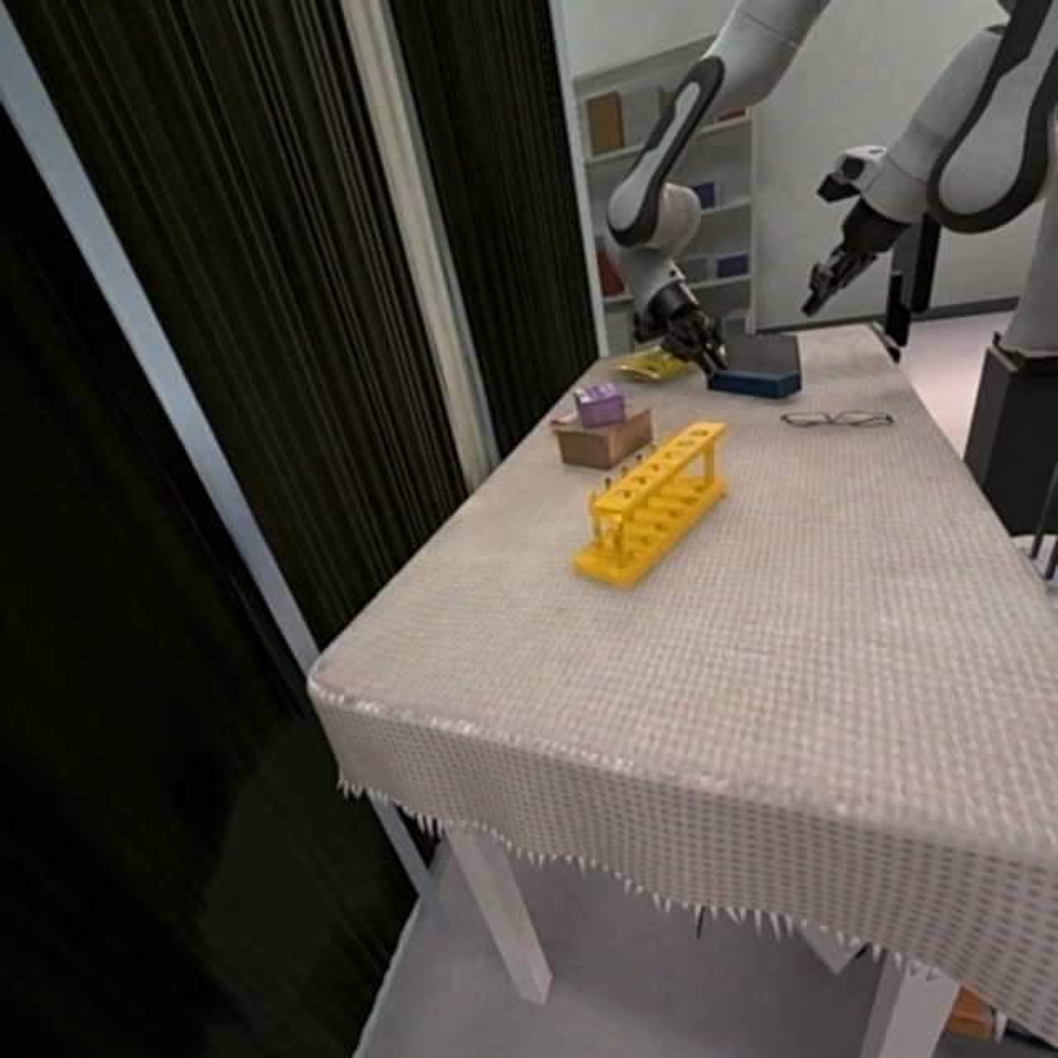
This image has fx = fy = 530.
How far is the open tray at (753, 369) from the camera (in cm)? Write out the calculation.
Physical span ≈ 10.4 cm
Opposite edges: (753, 396), (754, 333)
Span in pixels = √((754 - 753)² + (396 - 333)²) = 63 px
Depth = focal length · physical span / span in pixels = 530 · 10.4 / 63 = 87.5 cm
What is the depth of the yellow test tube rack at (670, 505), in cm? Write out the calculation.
Physical span ≈ 9.4 cm
Opposite edges: (621, 469), (684, 532)
Span in pixels = √((684 - 621)² + (532 - 469)²) = 89 px
Depth = focal length · physical span / span in pixels = 530 · 9.4 / 89 = 56.0 cm
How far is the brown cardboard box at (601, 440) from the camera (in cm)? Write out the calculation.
Physical span ≈ 13.8 cm
Opposite edges: (560, 451), (651, 429)
Span in pixels = √((651 - 560)² + (451 - 429)²) = 94 px
Depth = focal length · physical span / span in pixels = 530 · 13.8 / 94 = 77.8 cm
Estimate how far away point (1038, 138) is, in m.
0.488
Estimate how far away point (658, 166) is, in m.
0.808
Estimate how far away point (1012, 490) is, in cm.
85.0
